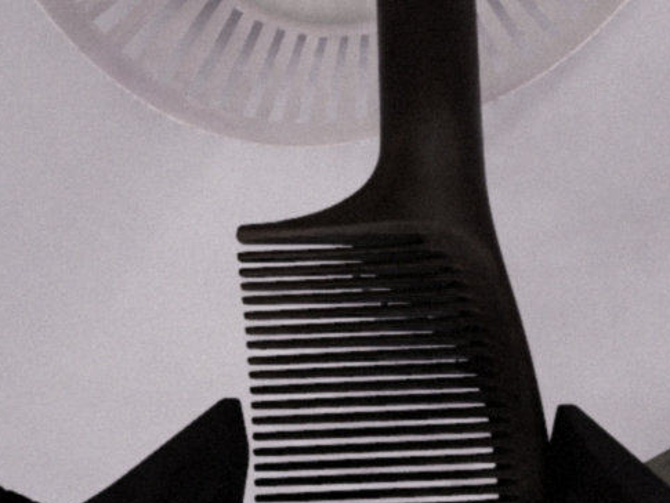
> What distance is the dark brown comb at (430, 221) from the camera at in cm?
~11.1 cm
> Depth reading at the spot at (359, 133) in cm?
~15.7 cm
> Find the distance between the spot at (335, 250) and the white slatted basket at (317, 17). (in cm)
~14.0 cm
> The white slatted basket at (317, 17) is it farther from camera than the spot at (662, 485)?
yes
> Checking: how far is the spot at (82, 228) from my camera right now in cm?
~28.3 cm
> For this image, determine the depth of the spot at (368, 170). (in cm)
~26.2 cm
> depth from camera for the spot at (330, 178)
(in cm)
~26.5 cm
